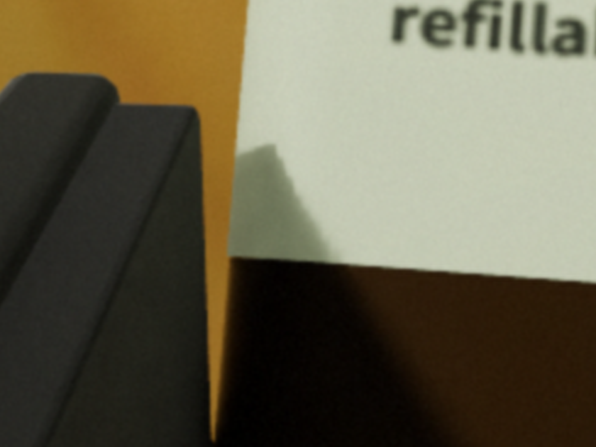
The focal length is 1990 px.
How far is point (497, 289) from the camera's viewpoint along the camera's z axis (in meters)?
0.08

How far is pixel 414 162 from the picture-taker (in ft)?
0.25

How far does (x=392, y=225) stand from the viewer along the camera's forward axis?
7.7 cm

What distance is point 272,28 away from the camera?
7.9 cm

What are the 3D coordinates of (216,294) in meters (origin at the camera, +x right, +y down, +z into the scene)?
(-0.007, 0.006, 0.168)

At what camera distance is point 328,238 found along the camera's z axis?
0.253 ft

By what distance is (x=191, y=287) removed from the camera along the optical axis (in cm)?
7.3

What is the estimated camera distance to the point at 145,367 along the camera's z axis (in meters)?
0.07

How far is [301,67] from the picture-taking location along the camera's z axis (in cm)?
7.8

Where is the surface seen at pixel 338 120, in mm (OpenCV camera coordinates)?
(2, -4, 77)

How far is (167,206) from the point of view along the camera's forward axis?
6.8cm

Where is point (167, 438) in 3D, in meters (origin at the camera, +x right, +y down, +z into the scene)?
(-0.004, 0.007, 0.069)
